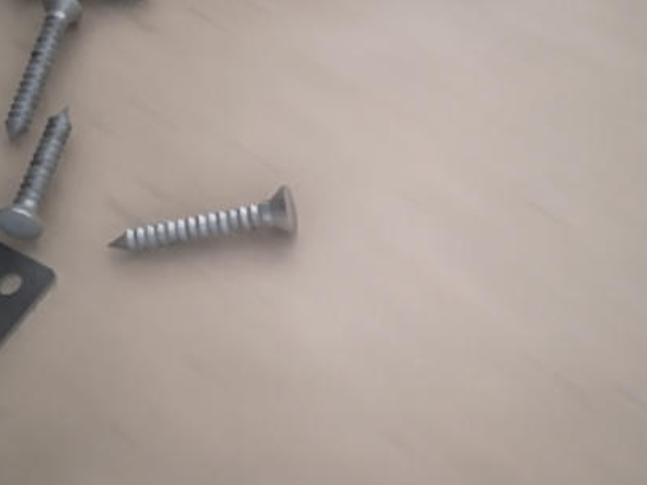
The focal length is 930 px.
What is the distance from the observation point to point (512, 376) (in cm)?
12.2

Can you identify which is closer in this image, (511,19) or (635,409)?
(635,409)

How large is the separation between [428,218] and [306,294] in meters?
0.02

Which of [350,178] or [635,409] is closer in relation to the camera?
[635,409]

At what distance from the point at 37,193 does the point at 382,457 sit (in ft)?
0.23

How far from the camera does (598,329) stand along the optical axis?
12.4 centimetres

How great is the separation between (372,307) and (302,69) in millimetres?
48

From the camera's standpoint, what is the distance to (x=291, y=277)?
0.449 feet

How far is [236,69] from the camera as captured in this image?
0.530 feet

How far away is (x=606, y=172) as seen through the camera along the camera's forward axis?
0.451 ft

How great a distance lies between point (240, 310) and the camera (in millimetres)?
135

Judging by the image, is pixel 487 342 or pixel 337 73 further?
pixel 337 73

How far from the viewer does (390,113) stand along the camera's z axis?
15.1 centimetres

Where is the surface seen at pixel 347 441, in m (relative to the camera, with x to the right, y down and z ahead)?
(0.003, 0.026, 0.122)

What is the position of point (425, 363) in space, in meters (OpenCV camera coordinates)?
(0.014, 0.016, 0.126)

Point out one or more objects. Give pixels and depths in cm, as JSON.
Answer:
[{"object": "silver screw", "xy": [210, 225], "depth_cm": 13.9}]

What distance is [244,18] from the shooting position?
0.552 ft
